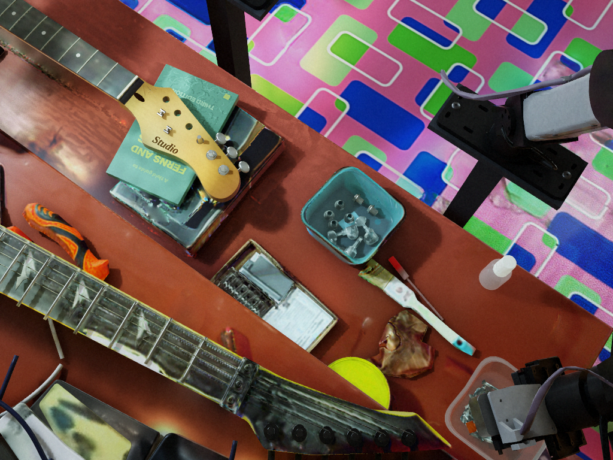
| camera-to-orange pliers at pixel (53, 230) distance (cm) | 64.6 |
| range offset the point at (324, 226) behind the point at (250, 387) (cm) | 37.6 |
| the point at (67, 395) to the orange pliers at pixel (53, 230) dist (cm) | 14.8 |
